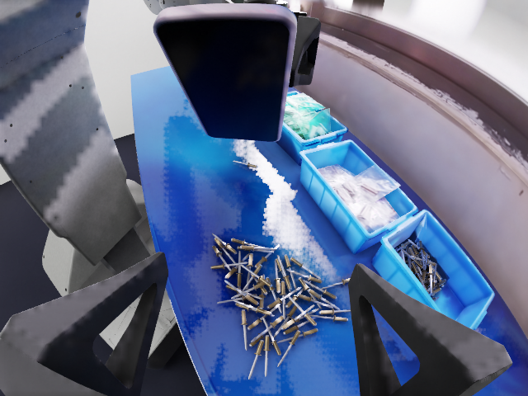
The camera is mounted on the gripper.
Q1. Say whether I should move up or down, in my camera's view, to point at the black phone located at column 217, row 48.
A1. up

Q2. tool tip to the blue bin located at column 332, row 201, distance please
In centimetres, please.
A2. roughly 21cm

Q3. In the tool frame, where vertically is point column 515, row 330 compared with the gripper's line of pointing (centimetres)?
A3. 18cm down

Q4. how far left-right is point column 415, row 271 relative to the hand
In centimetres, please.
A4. 18cm to the right

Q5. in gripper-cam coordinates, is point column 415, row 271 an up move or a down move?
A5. down

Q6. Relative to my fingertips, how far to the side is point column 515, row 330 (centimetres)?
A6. 37cm to the right

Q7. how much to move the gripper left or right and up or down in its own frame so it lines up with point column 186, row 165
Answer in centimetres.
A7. 12cm to the left, then 5cm down

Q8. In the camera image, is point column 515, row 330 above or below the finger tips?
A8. below

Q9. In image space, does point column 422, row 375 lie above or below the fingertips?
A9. below

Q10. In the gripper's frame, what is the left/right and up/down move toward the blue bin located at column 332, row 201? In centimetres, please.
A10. 8cm to the right, then 6cm down

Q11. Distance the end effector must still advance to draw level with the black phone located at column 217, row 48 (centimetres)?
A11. roughly 7cm

